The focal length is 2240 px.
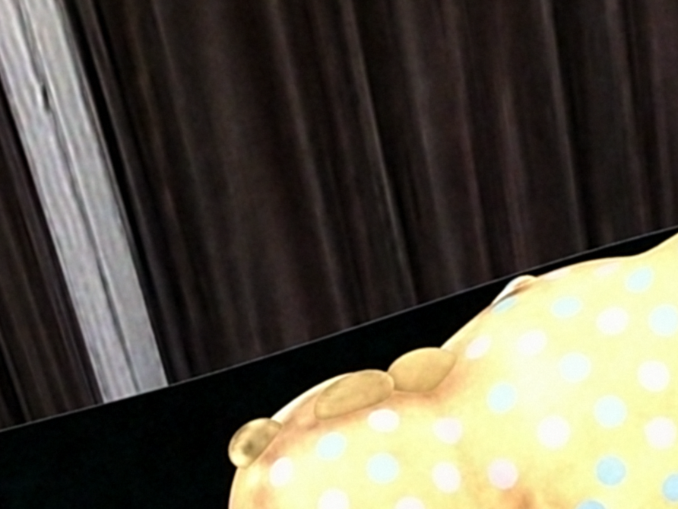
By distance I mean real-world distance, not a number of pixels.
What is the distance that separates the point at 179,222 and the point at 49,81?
136 mm

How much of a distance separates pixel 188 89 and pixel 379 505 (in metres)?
0.571

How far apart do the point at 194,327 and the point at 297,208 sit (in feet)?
0.347

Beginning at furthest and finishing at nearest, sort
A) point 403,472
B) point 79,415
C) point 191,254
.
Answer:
point 191,254 → point 79,415 → point 403,472

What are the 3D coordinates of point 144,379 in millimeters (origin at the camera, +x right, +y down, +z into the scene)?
(-118, 75, 1352)

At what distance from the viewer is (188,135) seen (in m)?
1.260

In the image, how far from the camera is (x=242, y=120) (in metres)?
1.260

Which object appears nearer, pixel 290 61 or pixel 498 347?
pixel 498 347

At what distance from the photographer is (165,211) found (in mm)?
1291

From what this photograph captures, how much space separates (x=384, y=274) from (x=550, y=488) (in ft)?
2.114

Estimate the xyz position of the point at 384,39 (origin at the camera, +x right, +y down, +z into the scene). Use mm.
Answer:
(25, -119, 1237)

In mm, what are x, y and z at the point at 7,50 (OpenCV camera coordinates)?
(-174, -107, 1177)

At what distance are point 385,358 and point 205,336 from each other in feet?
1.644

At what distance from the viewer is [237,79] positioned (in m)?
1.242

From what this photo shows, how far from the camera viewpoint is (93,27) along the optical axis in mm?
1206

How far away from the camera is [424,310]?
0.882 m

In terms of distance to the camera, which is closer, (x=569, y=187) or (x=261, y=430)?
(x=261, y=430)

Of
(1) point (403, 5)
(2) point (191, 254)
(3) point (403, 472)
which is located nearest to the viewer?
(3) point (403, 472)

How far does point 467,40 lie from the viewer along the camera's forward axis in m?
1.247

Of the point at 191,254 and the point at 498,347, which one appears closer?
the point at 498,347

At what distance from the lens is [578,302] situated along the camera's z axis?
728 mm

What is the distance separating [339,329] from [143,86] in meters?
0.220

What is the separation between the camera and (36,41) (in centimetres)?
118.8
